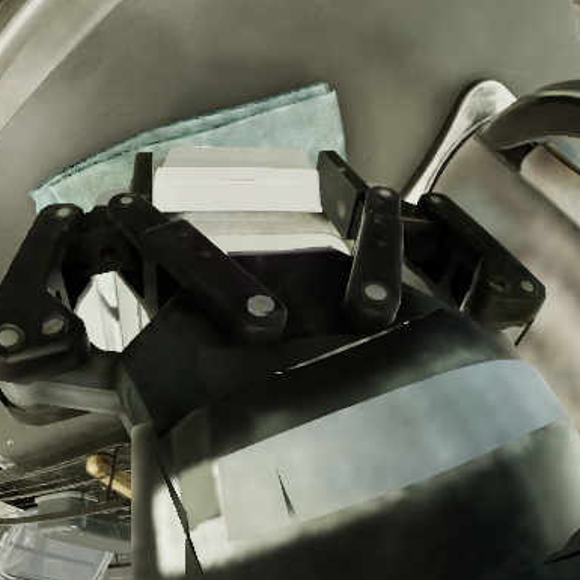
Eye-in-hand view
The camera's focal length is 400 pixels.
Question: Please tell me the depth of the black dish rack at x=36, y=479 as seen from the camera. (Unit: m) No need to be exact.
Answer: ~0.50 meters.

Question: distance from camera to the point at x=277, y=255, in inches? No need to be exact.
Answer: ~4 inches.

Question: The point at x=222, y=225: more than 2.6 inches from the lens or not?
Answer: Yep.

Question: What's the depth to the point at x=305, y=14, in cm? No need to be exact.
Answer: ~20 centimeters.

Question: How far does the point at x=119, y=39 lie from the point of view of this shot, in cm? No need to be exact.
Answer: ~17 centimeters.

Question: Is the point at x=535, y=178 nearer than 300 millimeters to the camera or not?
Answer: Yep.

